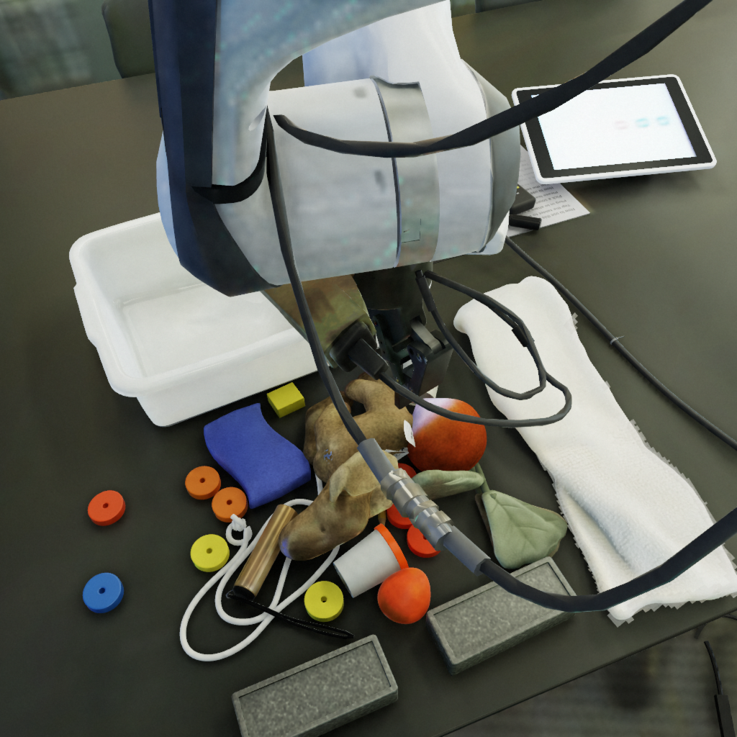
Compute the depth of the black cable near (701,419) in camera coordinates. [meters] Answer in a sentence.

The black cable near (701,419) lies at roughly 0.749 m from the camera.

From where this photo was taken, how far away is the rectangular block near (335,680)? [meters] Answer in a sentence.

Looking through the camera, the rectangular block near (335,680) is about 0.569 m away.

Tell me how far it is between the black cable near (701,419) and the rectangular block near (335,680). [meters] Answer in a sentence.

The direct distance between the black cable near (701,419) and the rectangular block near (335,680) works out to 0.465 m.

